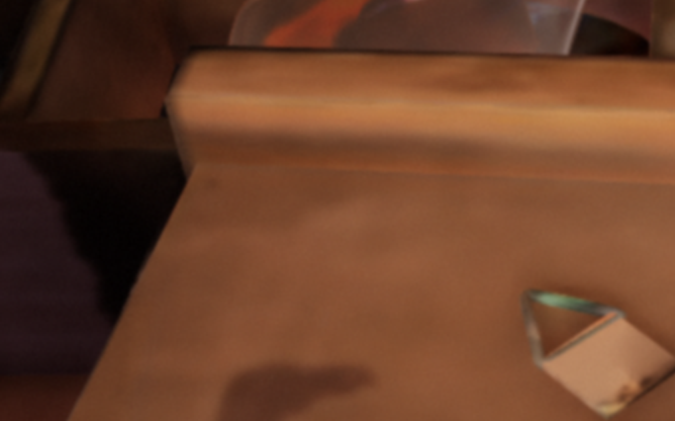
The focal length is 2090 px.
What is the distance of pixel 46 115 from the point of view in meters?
0.435

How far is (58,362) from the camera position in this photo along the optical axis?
46.4cm

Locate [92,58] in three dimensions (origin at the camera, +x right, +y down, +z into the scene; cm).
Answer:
(-5.4, -3.4, 46.3)

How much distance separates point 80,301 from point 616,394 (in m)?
0.182

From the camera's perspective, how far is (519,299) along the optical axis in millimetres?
308

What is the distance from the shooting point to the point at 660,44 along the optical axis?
41.0cm

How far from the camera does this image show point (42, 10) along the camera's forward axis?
0.453m

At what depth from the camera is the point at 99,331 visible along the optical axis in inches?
17.86

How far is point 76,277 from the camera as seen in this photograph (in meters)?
0.442

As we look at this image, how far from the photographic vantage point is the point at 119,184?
1.379ft

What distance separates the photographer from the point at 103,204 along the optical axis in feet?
1.395

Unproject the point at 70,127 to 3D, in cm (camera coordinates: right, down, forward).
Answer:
(-5.4, -1.7, 42.1)

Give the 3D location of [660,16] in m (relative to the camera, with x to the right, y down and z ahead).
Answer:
(0.064, -0.039, 0.416)
